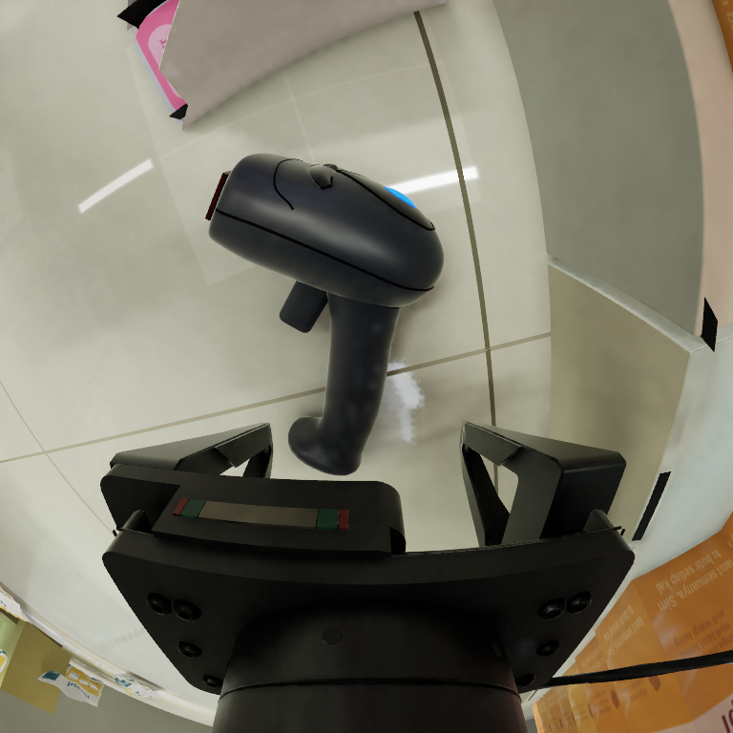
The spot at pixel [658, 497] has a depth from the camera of 129 mm.
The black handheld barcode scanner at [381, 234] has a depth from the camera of 125 mm.
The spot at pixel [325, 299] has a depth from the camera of 166 mm.
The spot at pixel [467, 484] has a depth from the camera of 140 mm.
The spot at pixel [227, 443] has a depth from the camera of 101 mm.
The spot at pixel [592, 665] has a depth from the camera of 236 mm.
